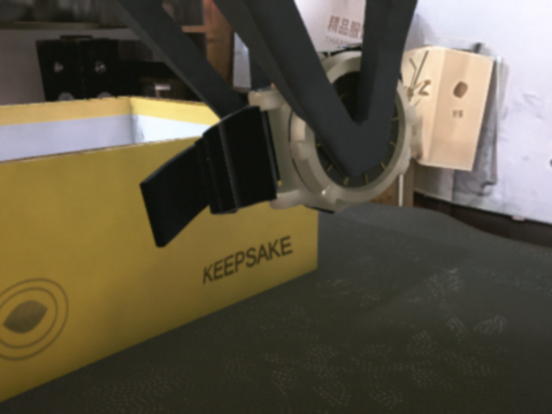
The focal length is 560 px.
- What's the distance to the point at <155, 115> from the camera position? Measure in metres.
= 0.528
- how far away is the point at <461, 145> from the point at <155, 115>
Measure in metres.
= 1.260
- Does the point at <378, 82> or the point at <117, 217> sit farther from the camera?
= point at <117, 217>
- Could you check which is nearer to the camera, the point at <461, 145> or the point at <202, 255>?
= point at <202, 255>
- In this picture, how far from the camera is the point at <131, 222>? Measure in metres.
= 0.300
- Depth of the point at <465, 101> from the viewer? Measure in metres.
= 1.597
